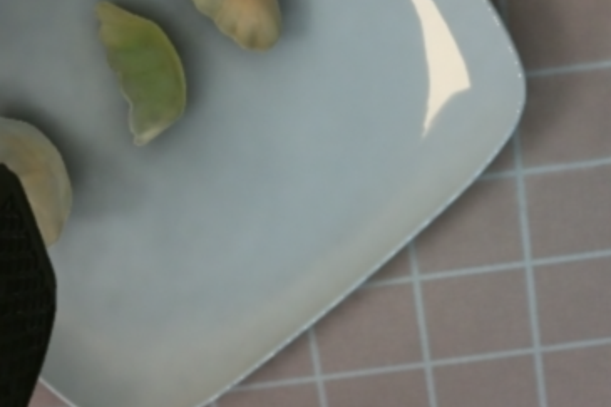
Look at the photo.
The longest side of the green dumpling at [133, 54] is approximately 4.5 cm.
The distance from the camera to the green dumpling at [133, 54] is 32.0 cm.
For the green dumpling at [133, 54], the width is 2.3 cm.
